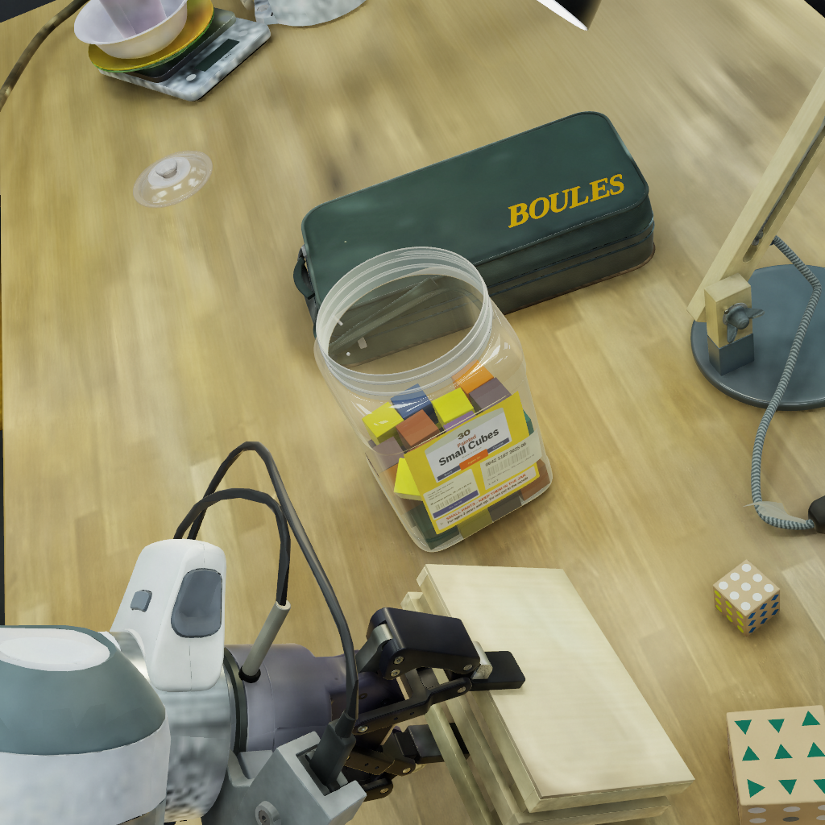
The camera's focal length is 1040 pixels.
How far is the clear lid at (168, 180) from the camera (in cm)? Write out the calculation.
Actual size ≈ 9.5 cm
Edge pixels: (134, 198), (211, 160)
Size in the image = √((211 - 134)² + (198 - 160)²) = 86 px
Depth = focal length × actual size / size in the image = 1040 × 9.5 / 86 = 114.9 cm
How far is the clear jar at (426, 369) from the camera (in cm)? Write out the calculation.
Actual size ≈ 21.3 cm
Edge pixels: (369, 259), (503, 516)
Size in the image = √((503 - 369)² + (516 - 259)²) = 290 px
Depth = focal length × actual size / size in the image = 1040 × 21.3 / 290 = 76.4 cm
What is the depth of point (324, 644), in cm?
76.0
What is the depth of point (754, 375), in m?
0.80
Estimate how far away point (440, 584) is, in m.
0.62
